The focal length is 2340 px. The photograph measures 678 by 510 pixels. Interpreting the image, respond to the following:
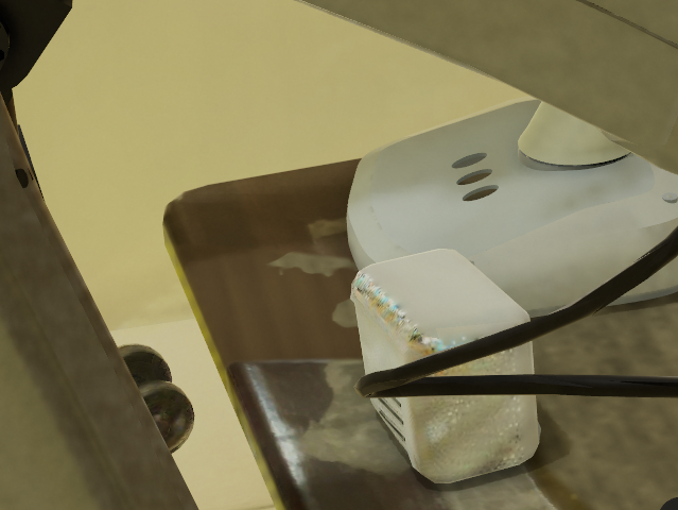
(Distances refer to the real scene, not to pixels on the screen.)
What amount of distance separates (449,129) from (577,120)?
89 millimetres

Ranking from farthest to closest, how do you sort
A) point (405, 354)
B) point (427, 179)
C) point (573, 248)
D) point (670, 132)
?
point (427, 179)
point (573, 248)
point (405, 354)
point (670, 132)

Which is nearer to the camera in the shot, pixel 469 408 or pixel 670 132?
pixel 670 132

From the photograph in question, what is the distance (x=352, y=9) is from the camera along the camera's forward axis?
1.408 ft

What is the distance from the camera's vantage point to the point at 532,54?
423 mm

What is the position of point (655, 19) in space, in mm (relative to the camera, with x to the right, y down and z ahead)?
(55, -41, 409)

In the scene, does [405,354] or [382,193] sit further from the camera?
[382,193]

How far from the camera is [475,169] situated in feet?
3.631

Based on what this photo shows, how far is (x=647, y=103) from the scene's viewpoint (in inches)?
16.43

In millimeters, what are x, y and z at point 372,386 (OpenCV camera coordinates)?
(8, 31, 558)

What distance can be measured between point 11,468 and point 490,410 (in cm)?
44.8

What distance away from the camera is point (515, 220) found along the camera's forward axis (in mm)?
1059

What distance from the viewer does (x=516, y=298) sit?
104.1 cm

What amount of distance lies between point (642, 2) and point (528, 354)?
534mm

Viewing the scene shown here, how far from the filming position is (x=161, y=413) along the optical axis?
1381mm

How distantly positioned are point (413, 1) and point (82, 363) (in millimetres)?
133

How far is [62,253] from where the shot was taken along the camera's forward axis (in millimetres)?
521

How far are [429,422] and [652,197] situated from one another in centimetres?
18.7

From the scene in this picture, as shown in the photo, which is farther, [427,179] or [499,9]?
[427,179]

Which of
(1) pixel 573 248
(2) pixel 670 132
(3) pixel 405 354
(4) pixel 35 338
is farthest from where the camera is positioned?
(1) pixel 573 248

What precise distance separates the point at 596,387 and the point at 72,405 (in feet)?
0.504

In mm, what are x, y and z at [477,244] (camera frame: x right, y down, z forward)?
(62, -5, 1051)

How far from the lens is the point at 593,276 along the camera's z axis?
3.418 ft
